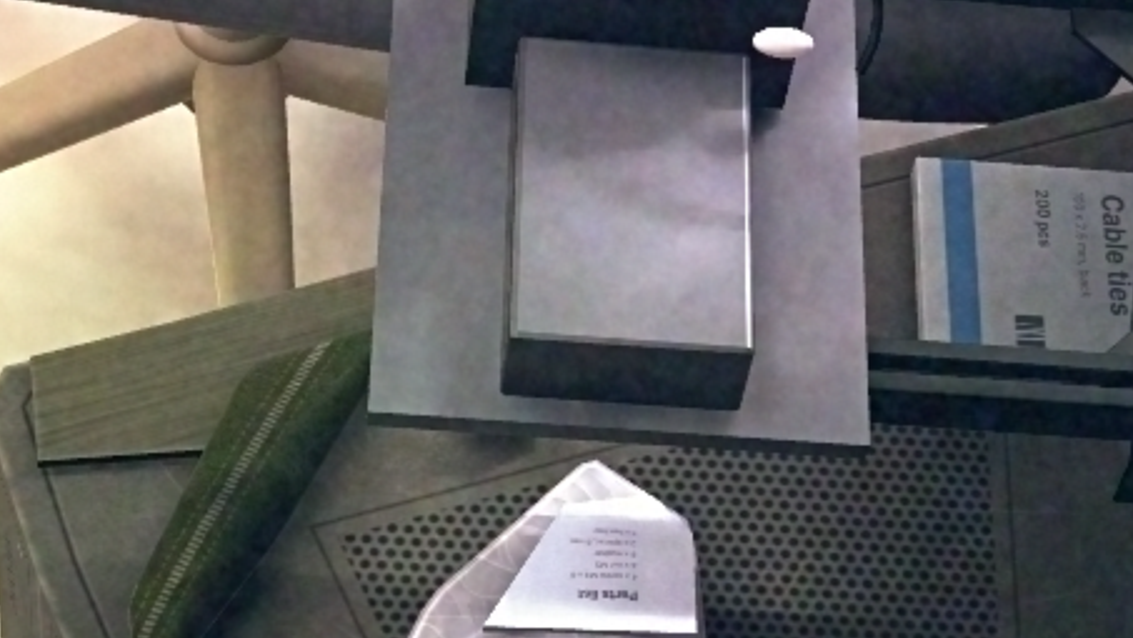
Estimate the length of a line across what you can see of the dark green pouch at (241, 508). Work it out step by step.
Actual size ≈ 3.8 cm
Edge pixels: (190, 478), (281, 532)
Apparent size = √((281 - 190)² + (532 - 478)²) = 106 px
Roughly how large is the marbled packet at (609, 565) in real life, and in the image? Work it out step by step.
Actual size ≈ 6.0 cm
Edge pixels: (525, 561), (695, 571)
Apparent size = √((695 - 525)² + (571 - 561)²) = 170 px
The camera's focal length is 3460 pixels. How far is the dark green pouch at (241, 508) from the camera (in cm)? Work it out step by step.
Depth = focal length × actual size / apparent size = 3460 × 3.8 / 106 = 124.0 cm
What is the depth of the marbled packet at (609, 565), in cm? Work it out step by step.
Depth = focal length × actual size / apparent size = 3460 × 6.0 / 170 = 122.1 cm
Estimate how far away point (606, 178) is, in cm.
104.4
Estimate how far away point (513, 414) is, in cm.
102.9
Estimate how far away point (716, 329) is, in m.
1.016
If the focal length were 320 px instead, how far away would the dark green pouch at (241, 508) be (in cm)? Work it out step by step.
Depth = focal length × actual size / apparent size = 320 × 3.8 / 106 = 11.5 cm
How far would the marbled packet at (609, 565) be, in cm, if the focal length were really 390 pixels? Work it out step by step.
Depth = focal length × actual size / apparent size = 390 × 6.0 / 170 = 13.8 cm
